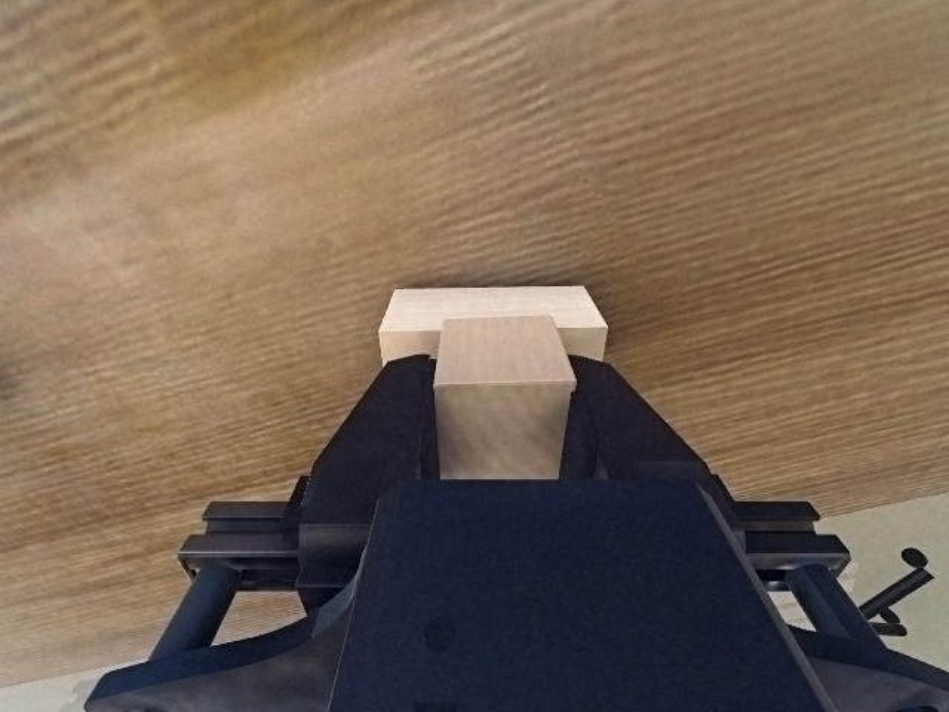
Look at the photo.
Along the direction of approach, how far does the spot at pixel (37, 43) lie ahead of the tips in millimetres? Tell me briefly.
=> About 44 millimeters, forward only.
Would you say the spot at pixel (334, 365) is less than 50 millimeters from the gripper's fingertips? (yes/no)
=> No
How far ahead along the tool axis is the spot at pixel (165, 565) from the TCP in millimetres? Tell me briefly.
=> Roughly 41 millimeters.
Move the jaws to point at the spot at pixel (165, 565): how far each way in millimetres? Tell me briefly.
=> Jog 161 millimeters to the left and 137 millimeters down.
Aligning with the spot at pixel (37, 43). Lateral correction? Vertical correction in millimetres? Tell me briefly.
=> Jog 114 millimeters to the left and 74 millimeters up.
